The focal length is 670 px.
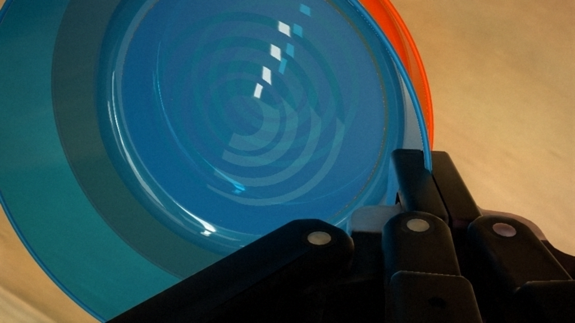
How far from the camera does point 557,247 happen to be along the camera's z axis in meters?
0.235

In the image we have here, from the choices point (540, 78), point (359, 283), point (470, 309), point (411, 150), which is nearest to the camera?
point (470, 309)

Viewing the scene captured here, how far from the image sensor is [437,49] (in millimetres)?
221

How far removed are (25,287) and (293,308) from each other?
236 mm

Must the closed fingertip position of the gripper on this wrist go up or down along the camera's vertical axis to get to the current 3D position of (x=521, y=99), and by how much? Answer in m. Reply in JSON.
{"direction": "up", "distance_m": 0.025}

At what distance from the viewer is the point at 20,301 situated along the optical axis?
1.045 feet

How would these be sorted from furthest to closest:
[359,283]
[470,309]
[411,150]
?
[411,150] → [359,283] → [470,309]

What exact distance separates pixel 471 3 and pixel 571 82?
40mm

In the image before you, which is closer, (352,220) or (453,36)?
(352,220)

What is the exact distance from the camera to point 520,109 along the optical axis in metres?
0.221

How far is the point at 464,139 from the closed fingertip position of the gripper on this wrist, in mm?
72

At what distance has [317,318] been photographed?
0.115 m

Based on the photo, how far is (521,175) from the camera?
22.9 centimetres

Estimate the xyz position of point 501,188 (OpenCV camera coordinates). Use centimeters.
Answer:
(7.4, 0.9, 23.3)

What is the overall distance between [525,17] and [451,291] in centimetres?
14.2

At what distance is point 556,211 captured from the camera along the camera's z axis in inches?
9.07

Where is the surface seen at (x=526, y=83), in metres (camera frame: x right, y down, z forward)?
(0.077, -0.025, 0.217)

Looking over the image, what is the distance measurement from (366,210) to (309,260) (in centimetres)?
3.1

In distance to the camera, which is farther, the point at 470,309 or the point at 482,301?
the point at 482,301

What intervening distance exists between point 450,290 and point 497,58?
141 millimetres

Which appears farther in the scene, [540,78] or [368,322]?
[540,78]

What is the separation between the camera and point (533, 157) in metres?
0.226

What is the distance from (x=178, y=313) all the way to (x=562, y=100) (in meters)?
0.166

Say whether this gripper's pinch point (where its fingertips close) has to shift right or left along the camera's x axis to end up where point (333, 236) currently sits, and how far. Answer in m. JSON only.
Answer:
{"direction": "left", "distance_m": 0.023}

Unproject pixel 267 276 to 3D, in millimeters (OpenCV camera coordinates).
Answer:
(-3, 18, 103)

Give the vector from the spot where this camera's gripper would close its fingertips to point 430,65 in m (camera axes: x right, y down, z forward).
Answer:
(0.016, -0.037, 0.058)

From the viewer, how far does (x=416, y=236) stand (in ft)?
0.382
